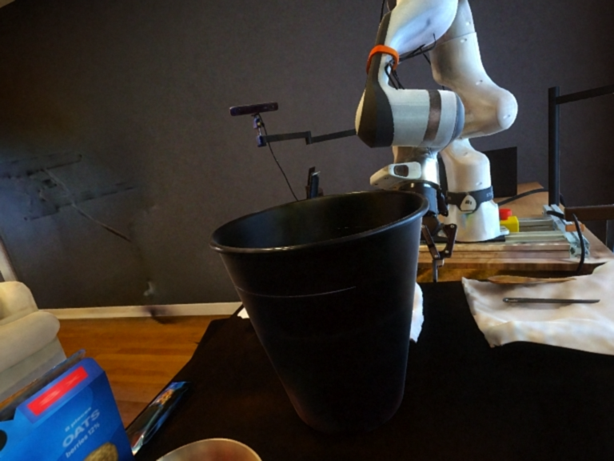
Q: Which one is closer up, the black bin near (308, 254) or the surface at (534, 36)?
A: The black bin near (308, 254).
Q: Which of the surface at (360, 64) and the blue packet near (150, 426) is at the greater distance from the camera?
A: The surface at (360, 64).
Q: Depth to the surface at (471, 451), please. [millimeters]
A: 347 millimeters.
